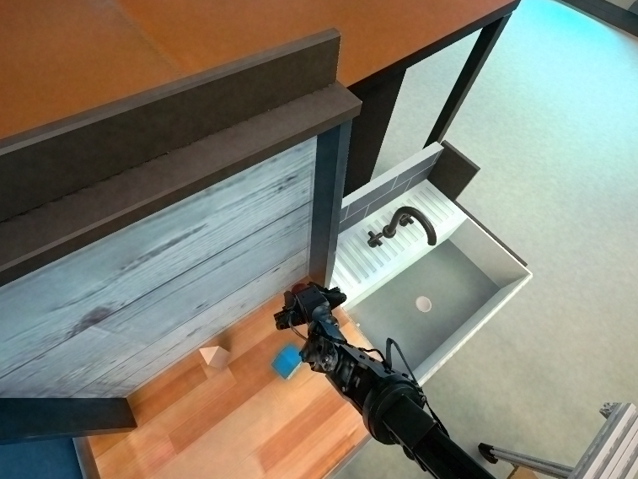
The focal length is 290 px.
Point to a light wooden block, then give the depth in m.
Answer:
(215, 357), 0.392 m

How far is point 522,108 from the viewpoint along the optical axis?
1.655m

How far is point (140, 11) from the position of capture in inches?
23.09

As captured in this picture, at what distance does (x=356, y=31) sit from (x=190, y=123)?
1.940 ft

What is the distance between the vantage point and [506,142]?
1.509 metres

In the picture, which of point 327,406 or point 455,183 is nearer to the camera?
point 327,406

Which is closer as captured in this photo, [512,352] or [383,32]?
[383,32]

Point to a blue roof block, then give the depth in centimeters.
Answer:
(286,365), 39.6 centimeters

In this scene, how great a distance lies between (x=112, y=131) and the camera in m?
0.138

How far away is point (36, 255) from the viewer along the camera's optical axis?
134 millimetres

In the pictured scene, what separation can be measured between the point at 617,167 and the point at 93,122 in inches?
84.00

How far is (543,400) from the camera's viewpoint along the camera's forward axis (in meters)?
0.937

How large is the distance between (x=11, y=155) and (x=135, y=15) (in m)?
0.662

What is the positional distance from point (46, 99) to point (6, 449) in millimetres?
492

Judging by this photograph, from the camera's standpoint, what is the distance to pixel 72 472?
418mm

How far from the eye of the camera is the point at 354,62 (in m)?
0.544

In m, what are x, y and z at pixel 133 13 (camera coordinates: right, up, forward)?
(-0.374, 0.455, 0.581)

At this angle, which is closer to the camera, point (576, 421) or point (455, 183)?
point (455, 183)

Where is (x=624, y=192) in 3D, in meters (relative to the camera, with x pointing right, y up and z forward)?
(1.477, 0.225, 1.390)
